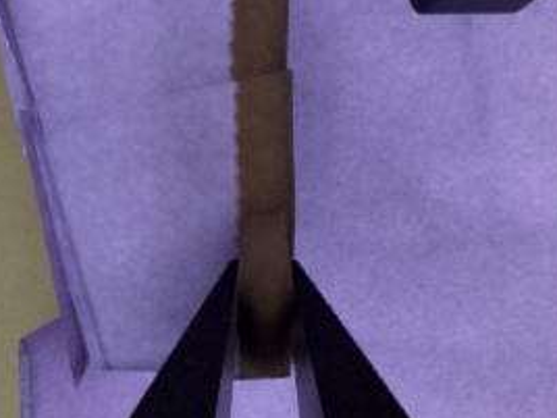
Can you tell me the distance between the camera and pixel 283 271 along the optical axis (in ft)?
0.38

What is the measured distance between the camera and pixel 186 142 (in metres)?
0.13

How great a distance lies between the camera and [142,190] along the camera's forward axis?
0.13 m

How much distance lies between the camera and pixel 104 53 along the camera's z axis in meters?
0.13

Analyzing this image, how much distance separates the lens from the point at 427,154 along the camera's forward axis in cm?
20.0

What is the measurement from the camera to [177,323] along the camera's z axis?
139 millimetres

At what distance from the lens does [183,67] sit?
0.13 meters

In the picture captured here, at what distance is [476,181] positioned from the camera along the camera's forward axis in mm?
200

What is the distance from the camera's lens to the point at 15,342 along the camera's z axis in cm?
24.8
